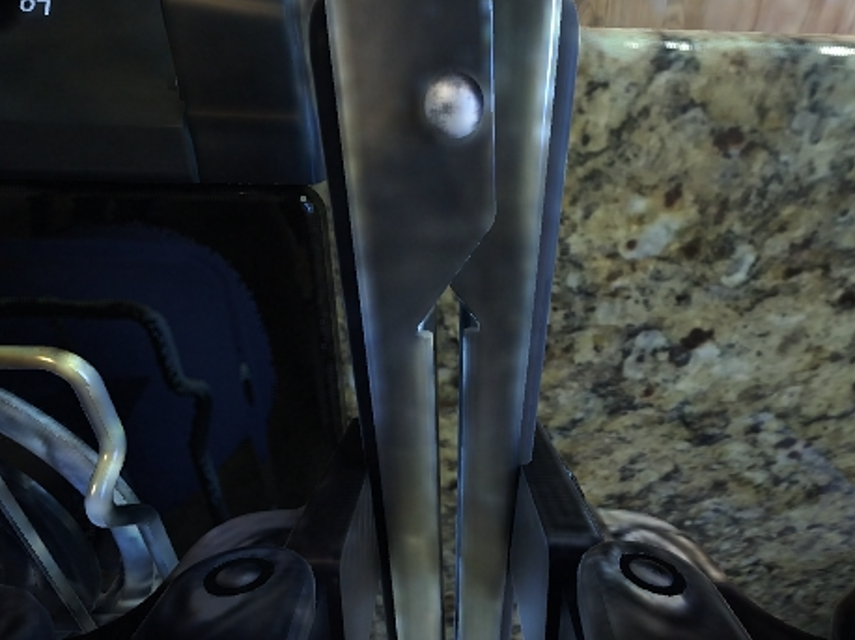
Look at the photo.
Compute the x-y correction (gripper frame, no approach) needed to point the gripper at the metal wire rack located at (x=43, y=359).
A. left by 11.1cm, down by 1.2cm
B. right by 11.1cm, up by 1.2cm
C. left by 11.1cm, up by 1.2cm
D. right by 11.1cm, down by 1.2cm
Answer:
C. left by 11.1cm, up by 1.2cm
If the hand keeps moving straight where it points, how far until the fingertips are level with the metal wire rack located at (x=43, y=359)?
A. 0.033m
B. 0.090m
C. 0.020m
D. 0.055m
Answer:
A. 0.033m
